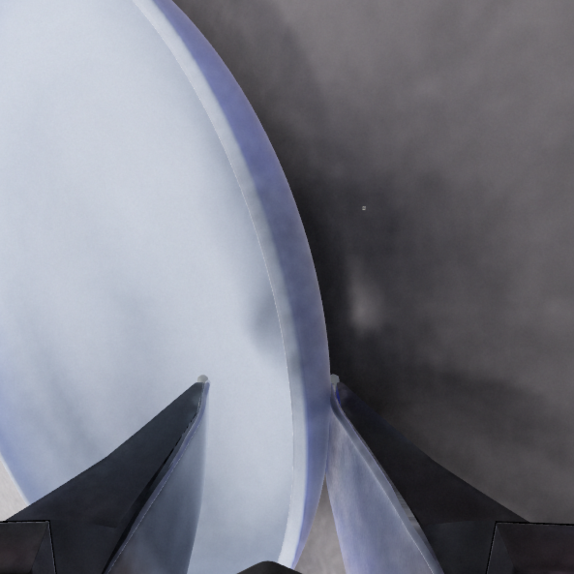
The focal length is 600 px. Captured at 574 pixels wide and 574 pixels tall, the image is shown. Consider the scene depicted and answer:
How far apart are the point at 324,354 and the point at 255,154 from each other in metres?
0.039

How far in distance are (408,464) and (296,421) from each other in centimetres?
2.1

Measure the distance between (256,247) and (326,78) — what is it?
1.61 inches

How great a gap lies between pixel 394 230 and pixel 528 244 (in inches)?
1.01

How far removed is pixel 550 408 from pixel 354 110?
0.064 m

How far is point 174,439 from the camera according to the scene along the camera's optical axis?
100 mm

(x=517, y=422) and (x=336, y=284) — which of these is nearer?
(x=517, y=422)

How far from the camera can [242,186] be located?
0.328ft

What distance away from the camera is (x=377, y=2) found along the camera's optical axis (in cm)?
10.5

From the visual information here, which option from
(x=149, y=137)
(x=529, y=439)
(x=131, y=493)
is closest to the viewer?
(x=131, y=493)

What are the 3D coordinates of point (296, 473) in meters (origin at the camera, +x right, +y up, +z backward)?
(0.002, -0.034, -0.109)

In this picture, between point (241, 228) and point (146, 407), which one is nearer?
point (241, 228)

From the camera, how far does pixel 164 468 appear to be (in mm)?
91

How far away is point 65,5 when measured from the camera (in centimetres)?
16.2

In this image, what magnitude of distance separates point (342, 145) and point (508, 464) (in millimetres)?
68

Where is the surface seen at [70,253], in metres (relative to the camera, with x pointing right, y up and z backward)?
(-0.073, 0.011, -0.204)

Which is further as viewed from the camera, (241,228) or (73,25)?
(73,25)

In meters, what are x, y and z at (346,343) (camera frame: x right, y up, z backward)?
(0.013, -0.012, -0.131)

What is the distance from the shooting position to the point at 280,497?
153 millimetres

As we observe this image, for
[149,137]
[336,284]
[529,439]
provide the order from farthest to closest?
1. [149,137]
2. [336,284]
3. [529,439]

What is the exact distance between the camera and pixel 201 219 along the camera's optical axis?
0.150 meters

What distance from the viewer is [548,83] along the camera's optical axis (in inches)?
3.51

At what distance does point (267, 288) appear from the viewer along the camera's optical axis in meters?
0.140
